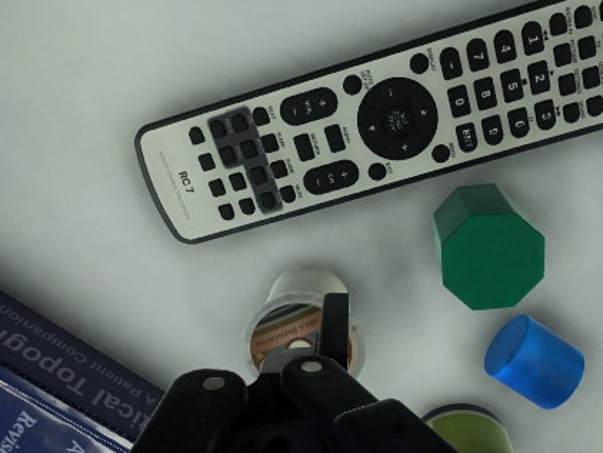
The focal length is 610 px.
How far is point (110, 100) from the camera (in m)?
0.250
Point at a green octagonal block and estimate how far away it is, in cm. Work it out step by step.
Location: (490, 225)
Edge pixels: (445, 287), (522, 209)
Size in pixels = sqrt((522 - 445)**2 + (287 - 209)**2) = 110 px
Real size ~ 4.4 cm
Distance = focal length * real size / size in pixels = 610 * 4.4 / 110 = 24.4 cm
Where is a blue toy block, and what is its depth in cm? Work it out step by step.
Location: (553, 377)
Edge pixels: (494, 336), (575, 389)
Size in pixels = sqrt((575 - 494)**2 + (389 - 336)**2) = 97 px
Real size ~ 4.2 cm
Distance = focal length * real size / size in pixels = 610 * 4.2 / 97 = 26.4 cm
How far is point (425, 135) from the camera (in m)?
0.231
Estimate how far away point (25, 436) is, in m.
0.260
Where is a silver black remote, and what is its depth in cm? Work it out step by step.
Location: (510, 66)
Edge pixels: (400, 43), (441, 174)
Size in pixels = sqrt((441 - 400)**2 + (174 - 43)**2) = 137 px
Real size ~ 5.0 cm
Distance = focal length * real size / size in pixels = 610 * 5.0 / 137 = 22.3 cm
